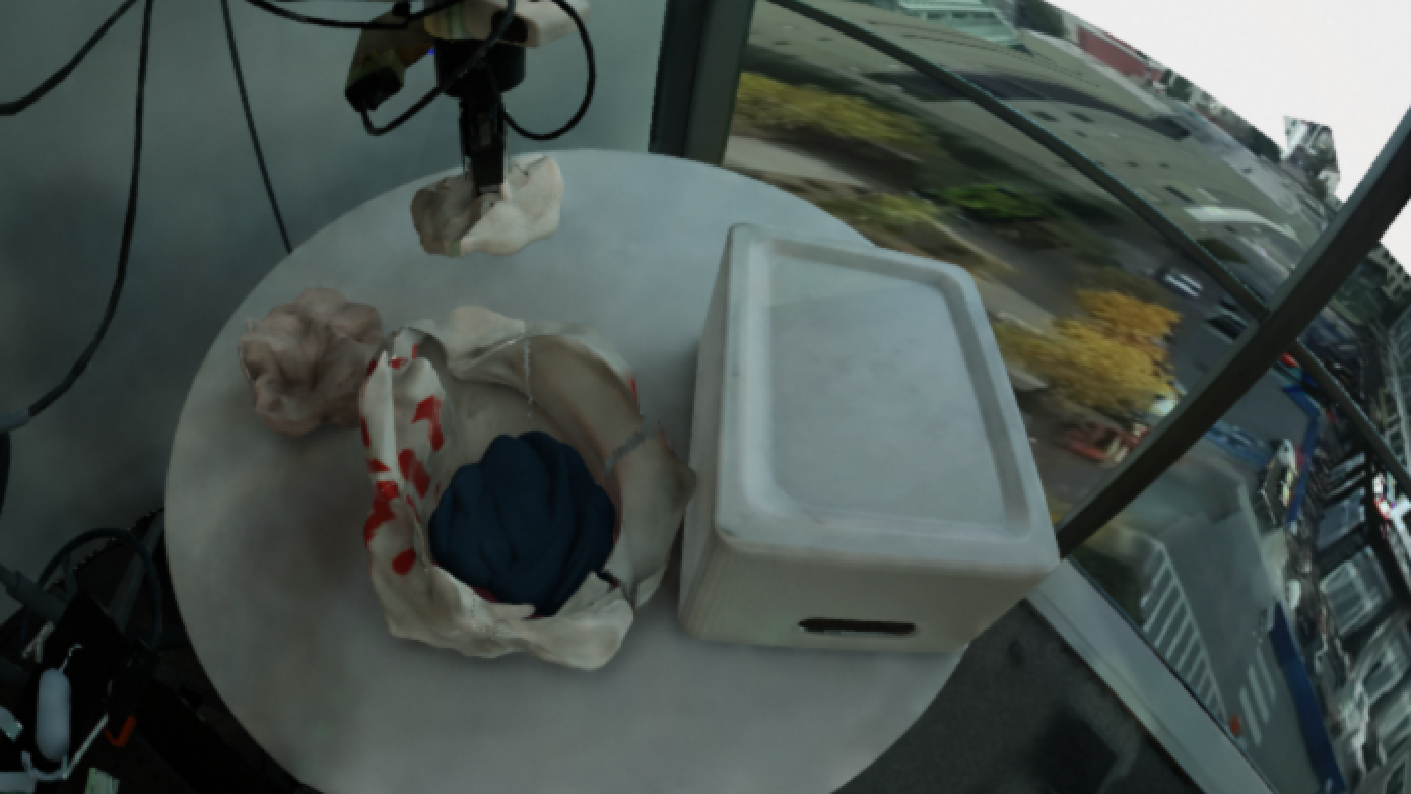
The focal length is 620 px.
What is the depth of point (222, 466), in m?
0.487
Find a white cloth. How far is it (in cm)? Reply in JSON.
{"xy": [455, 224], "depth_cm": 47.4}
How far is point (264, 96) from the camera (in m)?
0.743
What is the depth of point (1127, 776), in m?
1.218
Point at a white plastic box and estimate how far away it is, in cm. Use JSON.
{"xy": [817, 466], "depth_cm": 43.8}
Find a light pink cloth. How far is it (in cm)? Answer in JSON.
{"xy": [315, 332], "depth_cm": 53.0}
